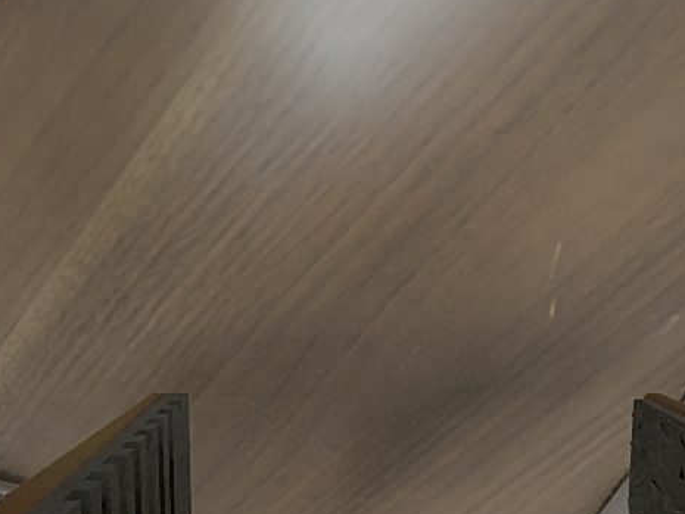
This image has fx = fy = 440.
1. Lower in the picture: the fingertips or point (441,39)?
the fingertips
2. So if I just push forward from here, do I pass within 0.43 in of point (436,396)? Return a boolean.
false
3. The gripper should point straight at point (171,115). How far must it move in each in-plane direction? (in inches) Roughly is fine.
left by 2 in, up by 3 in
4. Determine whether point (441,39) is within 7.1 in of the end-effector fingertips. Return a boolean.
true
